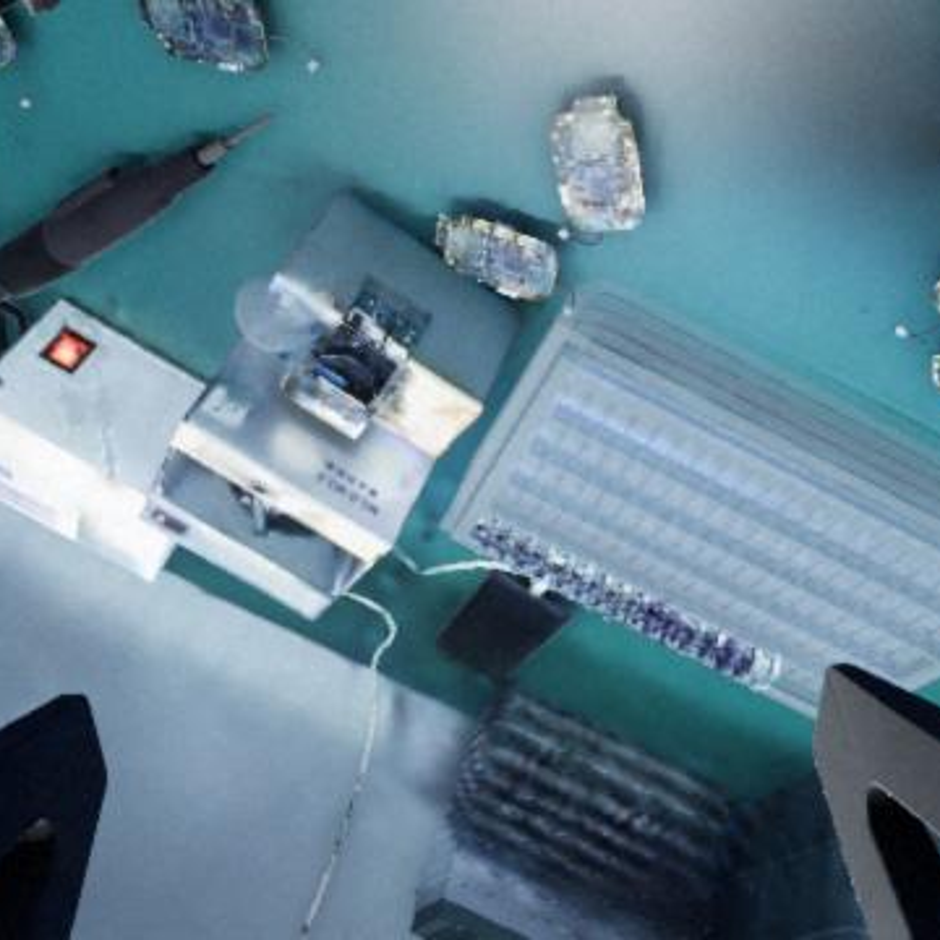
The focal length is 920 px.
- camera-to-clear tray near (x=742, y=531) distance (centimetres): 53.3
- left/right shift for the clear tray near (x=742, y=531) (centimetres; count right as positive): 16.8
- fingertips to the screw feeder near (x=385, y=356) along approach axis (centimetres): 35.4
- the spot at pixel (x=484, y=395) ahead of fingertips along the approach axis (centimetres): 36.0
- gripper approach distance the spot at pixel (x=390, y=473) (centimetres): 35.9
- the screw feeder lateral side relative to the gripper: left
- gripper approach offset of the spot at pixel (x=936, y=356) (centimetres): 31.9
